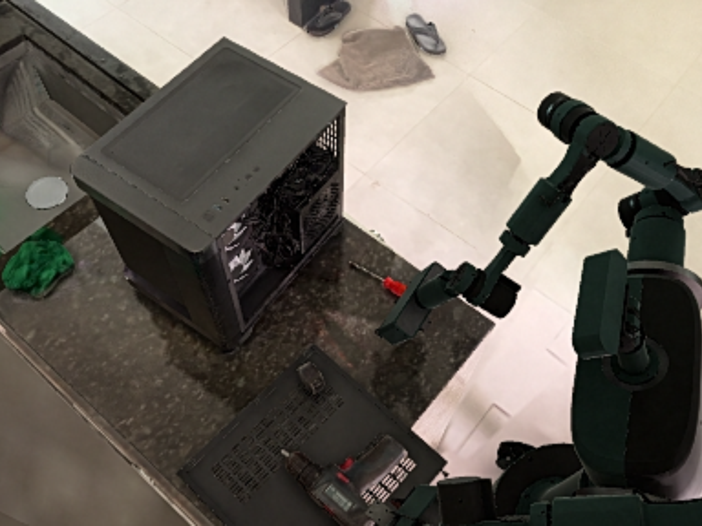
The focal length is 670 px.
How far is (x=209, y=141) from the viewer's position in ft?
3.612

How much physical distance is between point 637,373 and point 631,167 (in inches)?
13.28

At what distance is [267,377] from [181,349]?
0.180 meters

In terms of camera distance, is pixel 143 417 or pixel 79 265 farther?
pixel 79 265

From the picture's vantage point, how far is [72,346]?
4.330 ft

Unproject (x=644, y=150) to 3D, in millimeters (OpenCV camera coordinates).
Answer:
(470, -180, 1056)

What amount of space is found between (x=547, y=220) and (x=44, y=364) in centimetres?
82.0

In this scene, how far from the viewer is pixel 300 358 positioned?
1314 mm

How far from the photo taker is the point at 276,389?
4.204ft

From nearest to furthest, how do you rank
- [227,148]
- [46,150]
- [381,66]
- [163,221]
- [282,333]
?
1. [163,221]
2. [227,148]
3. [282,333]
4. [46,150]
5. [381,66]

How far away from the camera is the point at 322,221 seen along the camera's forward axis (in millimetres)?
1378

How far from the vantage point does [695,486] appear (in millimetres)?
973

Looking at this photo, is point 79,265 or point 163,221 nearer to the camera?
point 163,221

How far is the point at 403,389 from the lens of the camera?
1.289 metres

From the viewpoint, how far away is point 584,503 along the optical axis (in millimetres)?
697

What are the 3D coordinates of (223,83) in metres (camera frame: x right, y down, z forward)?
(-0.221, -0.313, 1.170)

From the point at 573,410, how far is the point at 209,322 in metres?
0.640
